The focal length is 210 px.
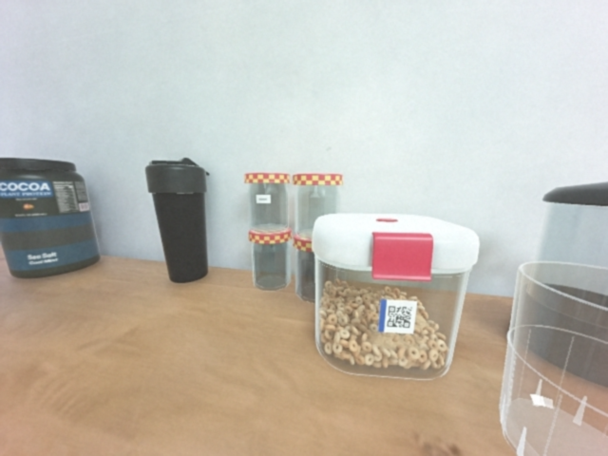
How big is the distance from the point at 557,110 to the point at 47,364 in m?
0.690

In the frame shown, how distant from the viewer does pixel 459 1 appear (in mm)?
285

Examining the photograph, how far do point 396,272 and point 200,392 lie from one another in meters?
0.201

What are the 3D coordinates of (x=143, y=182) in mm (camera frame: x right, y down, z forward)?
(-362, -102, 467)

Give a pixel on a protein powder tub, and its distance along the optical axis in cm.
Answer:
(43, 225), 39.5 cm

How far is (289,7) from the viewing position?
0.333 meters

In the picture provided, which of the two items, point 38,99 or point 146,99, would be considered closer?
point 146,99

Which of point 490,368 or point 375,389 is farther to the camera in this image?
point 490,368

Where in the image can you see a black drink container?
[175,210]

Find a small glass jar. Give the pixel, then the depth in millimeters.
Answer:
(278, 262), 350 millimeters

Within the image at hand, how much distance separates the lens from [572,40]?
26.8cm

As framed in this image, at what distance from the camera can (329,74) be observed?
339 millimetres

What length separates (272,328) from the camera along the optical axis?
0.878 feet

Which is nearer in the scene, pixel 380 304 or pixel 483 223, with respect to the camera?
pixel 380 304

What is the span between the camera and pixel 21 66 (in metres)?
0.480

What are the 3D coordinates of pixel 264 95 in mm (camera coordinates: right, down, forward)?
(-71, -237, 369)

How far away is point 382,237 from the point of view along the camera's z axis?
0.523 feet

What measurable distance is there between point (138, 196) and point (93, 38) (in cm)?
32.4

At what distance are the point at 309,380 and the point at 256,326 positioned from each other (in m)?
0.102

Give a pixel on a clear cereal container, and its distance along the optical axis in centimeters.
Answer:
(372,282), 17.5 centimeters

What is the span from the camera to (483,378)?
7.82 inches
